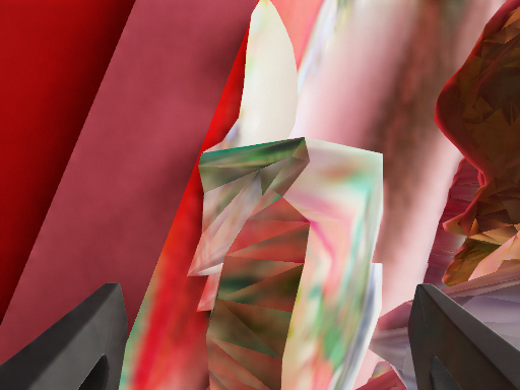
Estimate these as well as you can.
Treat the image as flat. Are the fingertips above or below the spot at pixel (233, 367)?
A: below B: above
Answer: B
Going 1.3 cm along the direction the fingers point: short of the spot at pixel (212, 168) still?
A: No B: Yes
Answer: B
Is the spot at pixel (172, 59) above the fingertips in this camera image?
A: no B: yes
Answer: B
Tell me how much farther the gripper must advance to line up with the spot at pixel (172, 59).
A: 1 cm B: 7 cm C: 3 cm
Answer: B
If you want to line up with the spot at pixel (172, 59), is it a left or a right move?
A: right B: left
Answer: B
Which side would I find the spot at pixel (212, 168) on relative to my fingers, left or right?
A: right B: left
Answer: B
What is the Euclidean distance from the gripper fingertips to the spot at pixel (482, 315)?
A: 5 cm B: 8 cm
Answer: B
